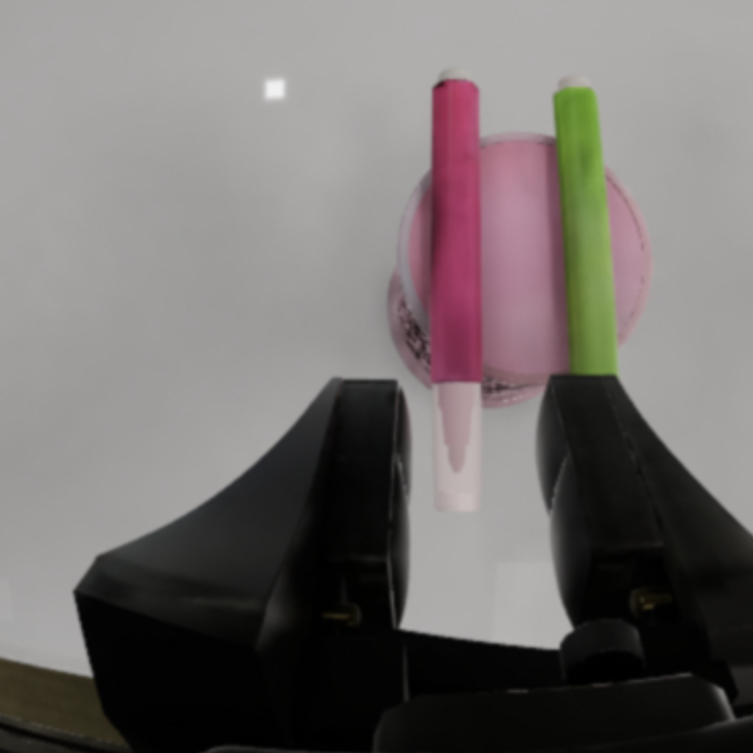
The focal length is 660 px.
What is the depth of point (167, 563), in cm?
5.6
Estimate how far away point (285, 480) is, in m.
0.079
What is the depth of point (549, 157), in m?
0.207
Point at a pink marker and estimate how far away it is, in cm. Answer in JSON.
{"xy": [445, 266], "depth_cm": 18.1}
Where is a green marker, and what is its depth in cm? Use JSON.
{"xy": [595, 321], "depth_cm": 18.3}
